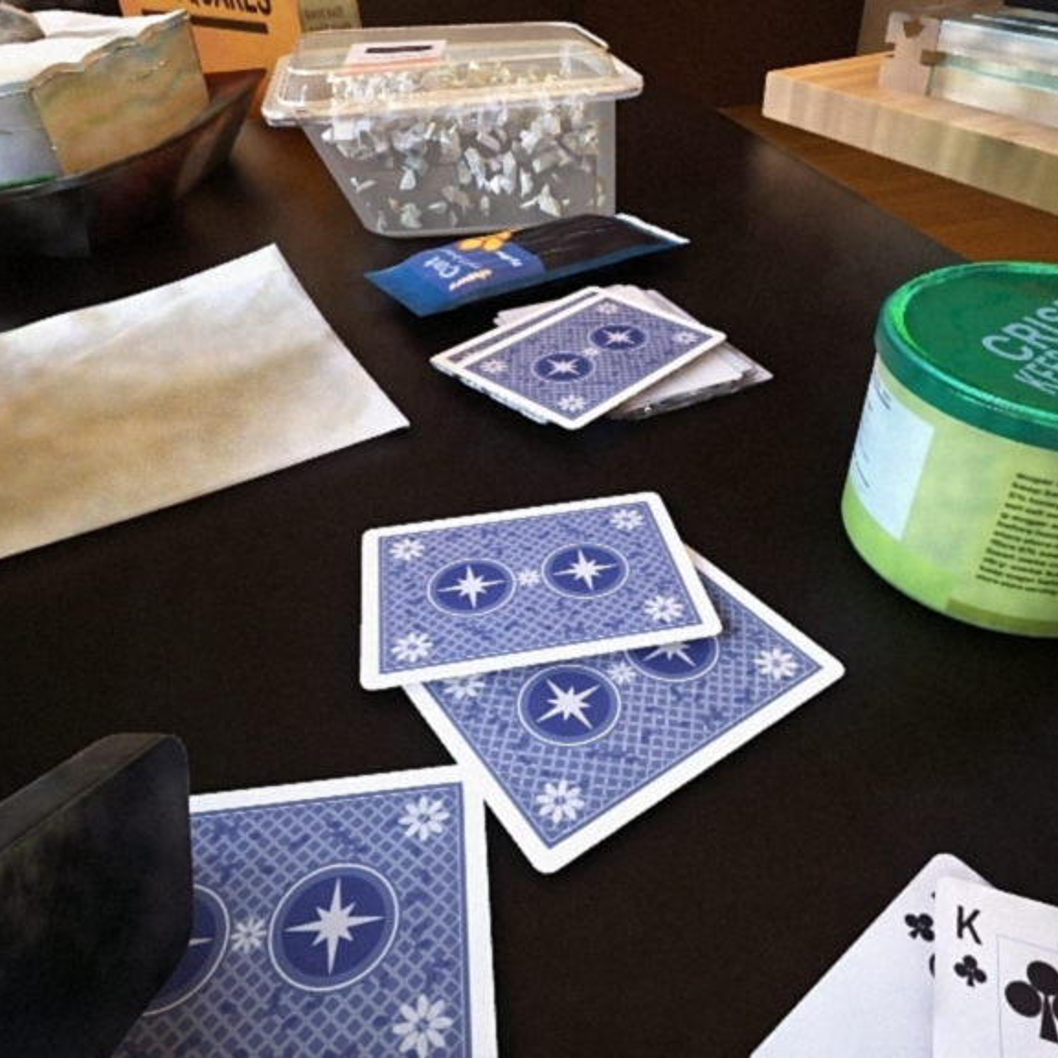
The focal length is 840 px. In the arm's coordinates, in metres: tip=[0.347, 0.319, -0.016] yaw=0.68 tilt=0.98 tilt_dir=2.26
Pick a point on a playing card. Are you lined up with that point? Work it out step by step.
Playing card: at (886, 968)
Going straight down, the gripper lands at: (614, 1037)
Offset right in the picture ≈ 0.048 m
Offset up in the picture ≈ 0.010 m
Picture right, in the arm's axes = (cos(yaw), sin(yaw)) = (cos(0.68), sin(0.68)) = (0.778, 0.629)
Picture up, in the arm's axes = (-sin(yaw), cos(yaw)) = (-0.629, 0.778)
Move = offset right × picture right + offset up × picture up = 0.048 × (0.778, 0.629) + 0.010 × (-0.629, 0.778) = (0.031, 0.038) m
New position = tip + move = (0.347, 0.319) + (0.031, 0.038) = (0.378, 0.357) m
Distance to move = √(0.031² + 0.038²) = 0.049 m
Lined up (within 0.02 m)? 0.049 ≥ 0.02, so no
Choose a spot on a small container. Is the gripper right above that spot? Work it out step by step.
Small container: at (926, 476)
Going straight down, the gripper lands at: (614, 1037)
Offset right in the picture ≈ 0.078 m
Offset up in the picture ≈ 0.106 m
Picture right, in the arm's axes = (cos(yaw), sin(yaw)) = (cos(0.68), sin(0.68)) = (0.778, 0.629)
Picture up, in the arm's axes = (-sin(yaw), cos(yaw)) = (-0.629, 0.778)
Move = offset right × picture right + offset up × picture up = 0.078 × (0.778, 0.629) + 0.106 × (-0.629, 0.778) = (-0.006, 0.132) m
New position = tip + move = (0.347, 0.319) + (-0.006, 0.132) = (0.341, 0.451) m
Distance to move = √((-0.006)² + 0.132²) = 0.132 m
Lined up (within 0.02 m)? 0.132 ≥ 0.02, so no
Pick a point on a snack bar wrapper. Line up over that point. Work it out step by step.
Snack bar wrapper: at (432, 281)
Going straight down, the gripper lands at: (614, 1037)
Offset right in the picture ≈ -0.064 m
Offset up in the picture ≈ 0.283 m
Picture right, in the arm's axes = (cos(yaw), sin(yaw)) = (cos(0.68), sin(0.68)) = (0.778, 0.629)
Picture up, in the arm's axes = (-sin(yaw), cos(yaw)) = (-0.629, 0.778)
Move = offset right × picture right + offset up × picture up = -0.064 × (0.778, 0.629) + 0.283 × (-0.629, 0.778) = (-0.228, 0.180) m
New position = tip + move = (0.347, 0.319) + (-0.228, 0.180) = (0.119, 0.499) m
Distance to move = √((-0.228)² + 0.180²) = 0.290 m
Lined up to begin with (within 0.02 m)? 0.290 ≥ 0.02, so no
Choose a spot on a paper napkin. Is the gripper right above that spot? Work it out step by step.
Paper napkin: at (259, 370)
Going straight down, the gripper lands at: (614, 1037)
Offset right in the picture ≈ -0.123 m
Offset up in the picture ≈ 0.225 m
Picture right, in the arm's axes = (cos(yaw), sin(yaw)) = (cos(0.68), sin(0.68)) = (0.778, 0.629)
Picture up, in the arm's axes = (-sin(yaw), cos(yaw)) = (-0.629, 0.778)
Move = offset right × picture right + offset up × picture up = -0.123 × (0.778, 0.629) + 0.225 × (-0.629, 0.778) = (-0.237, 0.098) m
New position = tip + move = (0.347, 0.319) + (-0.237, 0.098) = (0.110, 0.417) m
Distance to move = √((-0.237)² + 0.098²) = 0.256 m
Lined up (within 0.02 m)? 0.256 ≥ 0.02, so no
